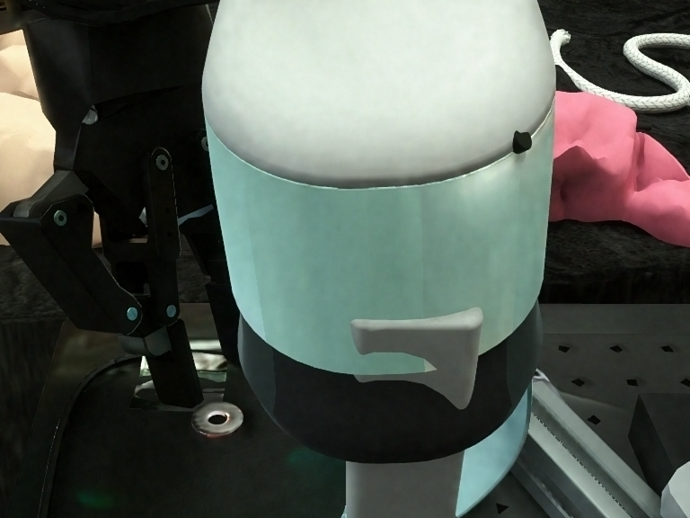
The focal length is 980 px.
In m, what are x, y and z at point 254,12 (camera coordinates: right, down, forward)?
(-0.022, -0.060, 0.241)

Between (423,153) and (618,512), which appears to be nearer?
(423,153)

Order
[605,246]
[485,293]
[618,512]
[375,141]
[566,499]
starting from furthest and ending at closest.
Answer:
[605,246] → [566,499] → [618,512] → [485,293] → [375,141]

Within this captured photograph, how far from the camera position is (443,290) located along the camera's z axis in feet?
0.750

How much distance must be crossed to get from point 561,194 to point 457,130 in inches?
17.77

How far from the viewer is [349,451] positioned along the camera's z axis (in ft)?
0.850

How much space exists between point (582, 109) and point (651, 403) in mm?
308

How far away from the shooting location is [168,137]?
1.253ft

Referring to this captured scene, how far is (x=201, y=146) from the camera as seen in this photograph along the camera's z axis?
15.23 inches

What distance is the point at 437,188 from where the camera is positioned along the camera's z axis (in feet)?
0.700

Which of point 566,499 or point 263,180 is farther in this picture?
point 566,499

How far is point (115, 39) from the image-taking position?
0.342 metres

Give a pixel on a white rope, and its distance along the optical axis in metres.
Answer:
(636, 42), 0.947 metres

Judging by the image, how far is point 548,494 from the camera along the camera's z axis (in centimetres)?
37.1

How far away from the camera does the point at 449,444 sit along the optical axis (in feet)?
0.847

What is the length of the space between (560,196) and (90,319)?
0.372m

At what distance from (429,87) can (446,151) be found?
0.050 feet

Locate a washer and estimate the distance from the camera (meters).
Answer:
[200, 422], 0.425 meters

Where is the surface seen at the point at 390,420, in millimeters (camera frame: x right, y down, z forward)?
(12, 41, 253)
